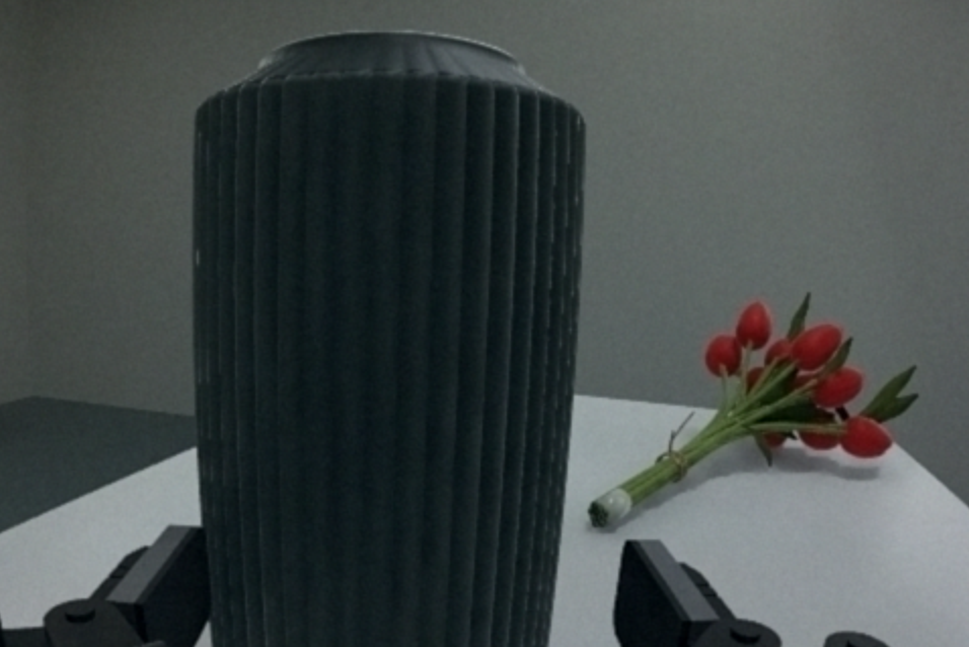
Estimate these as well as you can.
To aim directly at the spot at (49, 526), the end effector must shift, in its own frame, down.
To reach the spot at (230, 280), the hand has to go left.
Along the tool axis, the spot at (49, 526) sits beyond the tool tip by 21.0cm.
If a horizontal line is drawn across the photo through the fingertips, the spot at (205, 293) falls above it.
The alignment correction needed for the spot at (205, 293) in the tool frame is 4.6cm to the left and 5.6cm up.
